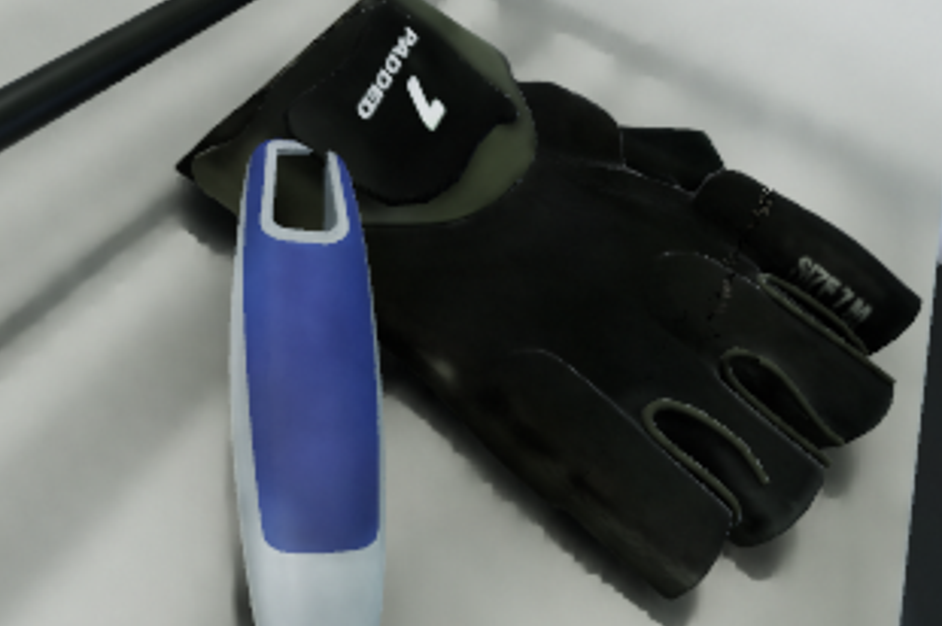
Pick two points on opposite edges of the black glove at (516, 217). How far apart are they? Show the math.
Actual size ≈ 14.7 cm
Opposite edges: (310, 45), (823, 472)
Size in the image = √((823 - 310)² + (472 - 45)²) = 667 px
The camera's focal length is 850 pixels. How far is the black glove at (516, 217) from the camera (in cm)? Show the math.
Depth = focal length · actual size / size in the image = 850 · 14.7 / 667 = 18.7 cm
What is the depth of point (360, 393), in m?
0.146
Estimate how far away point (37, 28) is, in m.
0.231
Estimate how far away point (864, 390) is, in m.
0.193
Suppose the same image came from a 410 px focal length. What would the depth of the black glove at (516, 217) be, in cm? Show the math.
Depth = focal length · actual size / size in the image = 410 · 14.7 / 667 = 9.0 cm
